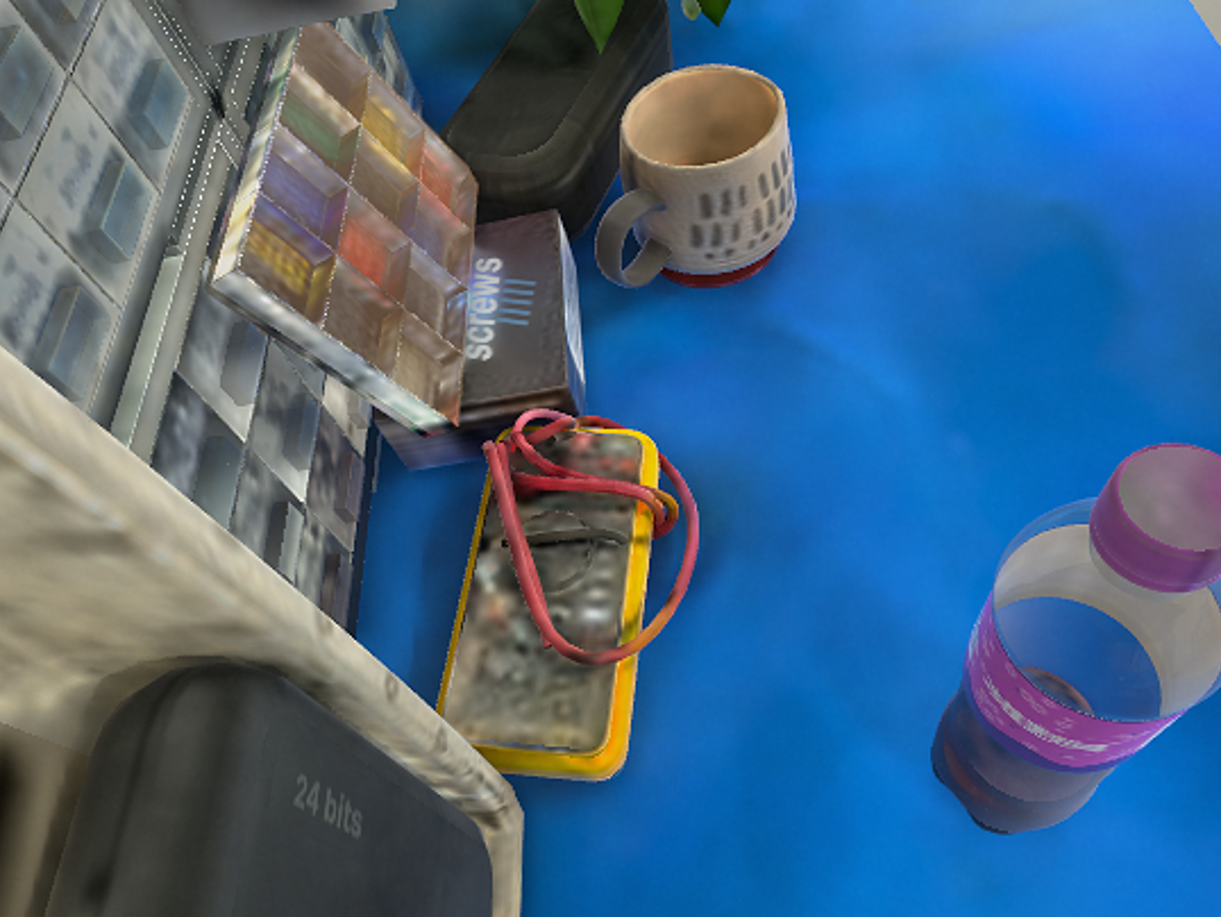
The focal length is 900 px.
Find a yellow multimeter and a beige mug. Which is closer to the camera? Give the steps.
Yellow multimeter: pixel (604, 489), depth ≈ 42.6 cm
Beige mug: pixel (693, 132), depth ≈ 57.2 cm
Comparison: 42.6 < 57.2
Closer to the camera: yellow multimeter
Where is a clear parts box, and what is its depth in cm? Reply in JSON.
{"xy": [352, 207], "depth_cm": 44.0}
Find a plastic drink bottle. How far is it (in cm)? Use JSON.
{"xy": [1042, 663], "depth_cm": 23.0}
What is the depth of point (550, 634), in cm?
39.6
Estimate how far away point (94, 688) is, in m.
0.25
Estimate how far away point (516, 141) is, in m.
0.55
